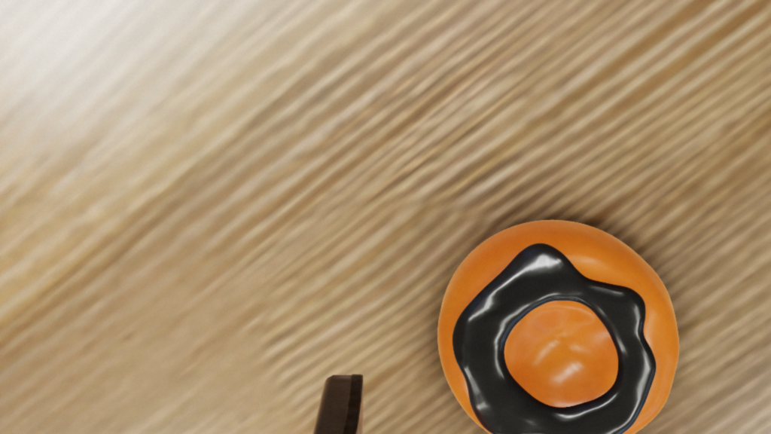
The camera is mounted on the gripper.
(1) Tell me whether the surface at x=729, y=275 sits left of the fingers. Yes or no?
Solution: No
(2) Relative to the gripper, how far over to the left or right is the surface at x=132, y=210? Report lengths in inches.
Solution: Left: 4.4 inches
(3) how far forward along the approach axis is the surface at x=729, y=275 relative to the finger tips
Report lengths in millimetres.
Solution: About 75 millimetres
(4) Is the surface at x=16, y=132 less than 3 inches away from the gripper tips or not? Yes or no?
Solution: No
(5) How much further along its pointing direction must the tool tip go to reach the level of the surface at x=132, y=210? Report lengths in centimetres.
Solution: About 7.6 centimetres
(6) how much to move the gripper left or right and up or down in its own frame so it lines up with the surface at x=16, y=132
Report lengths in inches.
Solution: Left: 5.6 inches; up: 1.4 inches
